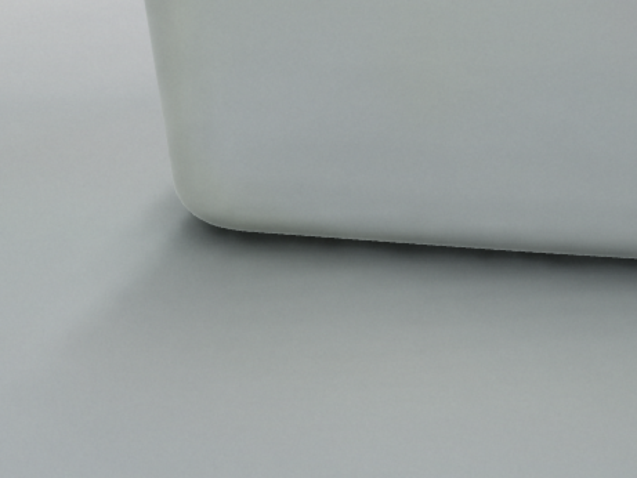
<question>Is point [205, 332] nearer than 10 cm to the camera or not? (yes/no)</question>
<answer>No</answer>
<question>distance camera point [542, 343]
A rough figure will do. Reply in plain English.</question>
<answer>That's 31 cm.</answer>
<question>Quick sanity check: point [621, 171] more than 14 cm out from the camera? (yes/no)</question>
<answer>Yes</answer>
